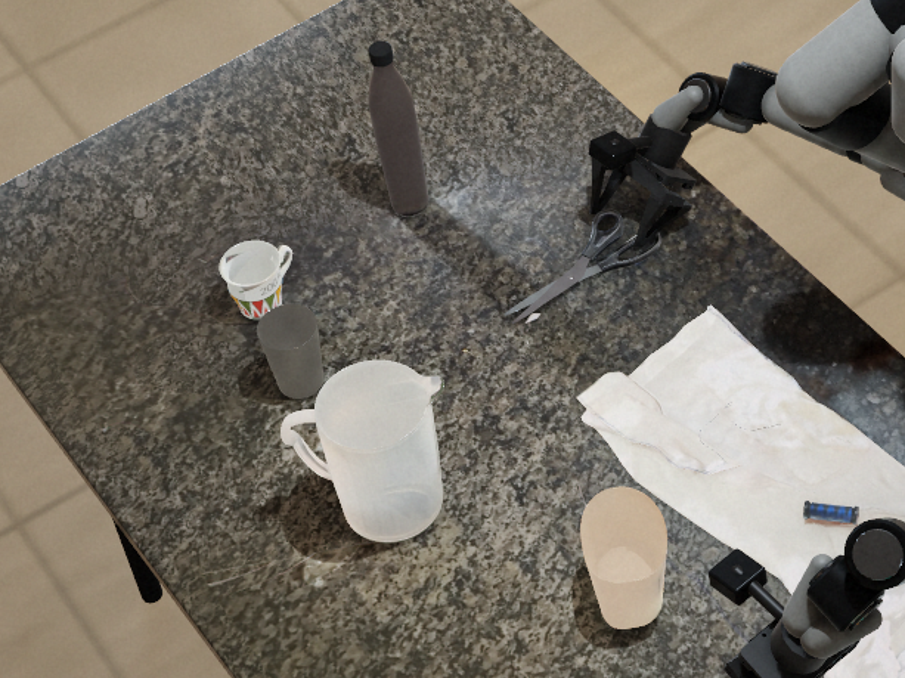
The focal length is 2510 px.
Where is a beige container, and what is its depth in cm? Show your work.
Location: (626, 536)
Endpoints: (615, 487), (638, 625)
Span in the image = √((638 − 615)² + (625 − 487)²) = 140 px
Real span ≈ 14.6 cm
Distance = focal length × real span ÷ span in the image = 2510 × 14.6 ÷ 140 = 261.8 cm
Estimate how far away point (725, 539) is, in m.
2.717
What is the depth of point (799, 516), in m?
2.726
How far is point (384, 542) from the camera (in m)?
2.755
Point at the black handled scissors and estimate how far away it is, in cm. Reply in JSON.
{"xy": [600, 237], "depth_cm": 302.7}
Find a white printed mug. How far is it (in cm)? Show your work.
Location: (263, 282)
Endpoints: (243, 313), (260, 240)
Span in the image = √((260 − 243)² + (313 − 240)²) = 75 px
Real span ≈ 9.0 cm
Distance = focal length × real span ÷ span in the image = 2510 × 9.0 ÷ 75 = 301.2 cm
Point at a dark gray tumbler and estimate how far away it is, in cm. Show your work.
Location: (287, 334)
Endpoints: (284, 304), (296, 398)
Span in the image = √((296 − 284)² + (398 − 304)²) = 95 px
Real span ≈ 11.4 cm
Distance = focal length × real span ÷ span in the image = 2510 × 11.4 ÷ 95 = 301.2 cm
